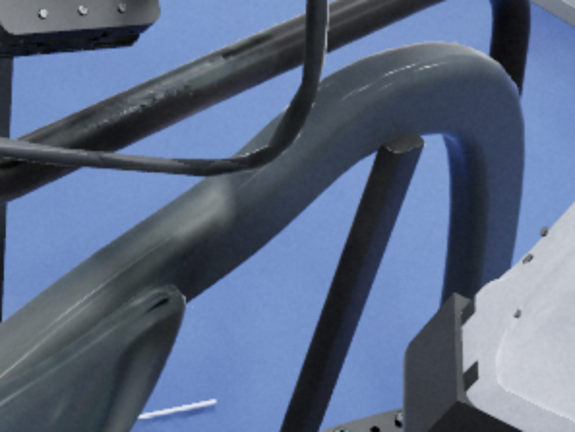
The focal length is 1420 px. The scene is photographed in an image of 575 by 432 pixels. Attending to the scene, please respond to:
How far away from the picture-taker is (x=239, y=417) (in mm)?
2168

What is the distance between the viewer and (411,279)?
2.466 m

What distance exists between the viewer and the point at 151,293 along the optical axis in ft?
3.743

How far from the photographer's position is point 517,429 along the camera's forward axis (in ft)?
1.981

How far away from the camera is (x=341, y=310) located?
1376 mm

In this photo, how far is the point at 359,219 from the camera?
132.2 centimetres

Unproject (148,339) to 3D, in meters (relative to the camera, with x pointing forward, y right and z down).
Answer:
(1.135, -0.112, 0.099)

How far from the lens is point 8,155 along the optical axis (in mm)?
501

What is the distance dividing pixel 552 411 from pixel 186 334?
171.2 cm

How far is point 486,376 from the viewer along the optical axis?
59.3cm

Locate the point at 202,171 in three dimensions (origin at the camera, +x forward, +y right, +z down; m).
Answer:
(0.481, -0.029, -0.015)

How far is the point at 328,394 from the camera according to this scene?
1463 mm

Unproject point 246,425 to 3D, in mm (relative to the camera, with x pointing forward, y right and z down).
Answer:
(2158, -62, 317)
